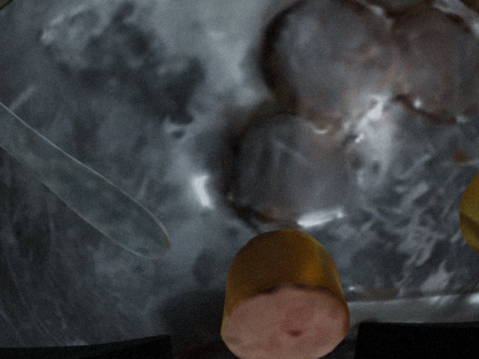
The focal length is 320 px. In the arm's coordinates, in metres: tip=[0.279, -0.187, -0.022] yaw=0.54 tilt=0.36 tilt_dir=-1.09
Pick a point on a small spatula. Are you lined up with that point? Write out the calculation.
Small spatula: pixel (88, 192)
Spot straight below the gripper: (265, 342)
Gap right in the picture ≈ -0.061 m
Gap up in the picture ≈ 0.034 m
Picture right, in the arm's axes = (cos(yaw), sin(yaw)) = (cos(0.54), sin(0.54)) = (0.858, 0.514)
Picture up, in the arm's axes = (-sin(yaw), cos(yaw)) = (-0.514, 0.858)
Move = gap right × picture right + gap up × picture up = -0.061 × (0.858, 0.514) + 0.034 × (-0.514, 0.858) = (-0.070, -0.002) m
Goal = tip + move = (0.279, -0.187) + (-0.070, -0.002) = (0.209, -0.189) m
Length of the move = √((-0.070)² + (-0.002)²) = 0.070 m
Lined up (within 0.02 m)? 0.070 ≥ 0.02, so no
